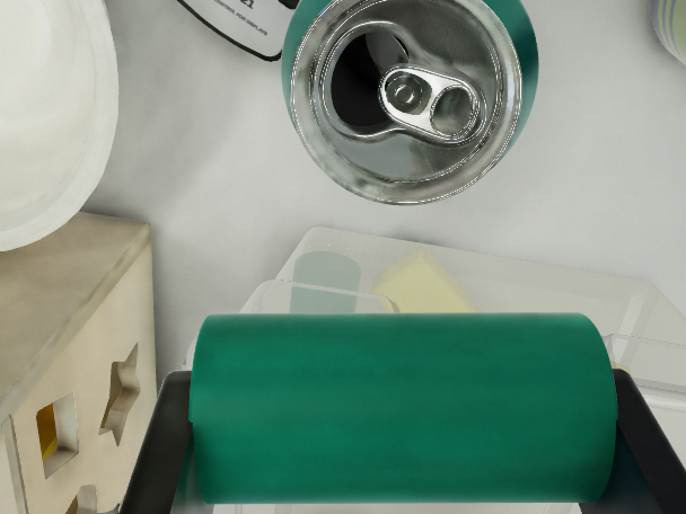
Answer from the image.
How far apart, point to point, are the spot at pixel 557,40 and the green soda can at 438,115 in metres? Approximately 0.127 meters.
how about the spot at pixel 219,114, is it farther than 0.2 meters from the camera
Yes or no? Yes.
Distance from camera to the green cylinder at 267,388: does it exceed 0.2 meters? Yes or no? No.
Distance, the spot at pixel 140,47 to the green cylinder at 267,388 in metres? Approximately 0.229 meters.
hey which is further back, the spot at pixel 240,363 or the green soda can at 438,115 The green soda can at 438,115.
